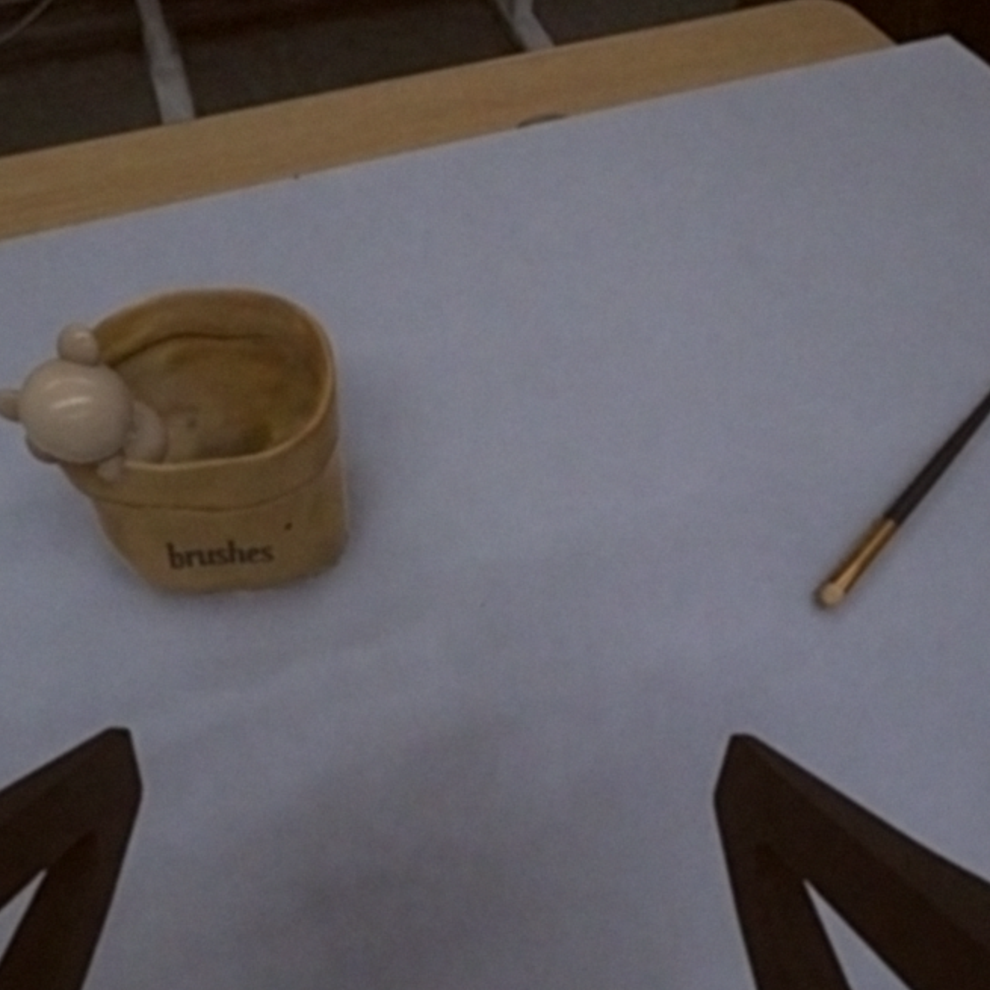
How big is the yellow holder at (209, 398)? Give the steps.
True span: about 8.0 cm
Edge pixels: (33, 455), (339, 430)
Span in the image = sqrt((339 - 33)^2 + (455 - 430)^2) = 307 px
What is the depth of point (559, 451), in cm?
29.0
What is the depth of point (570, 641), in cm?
25.2
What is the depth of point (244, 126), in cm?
42.0
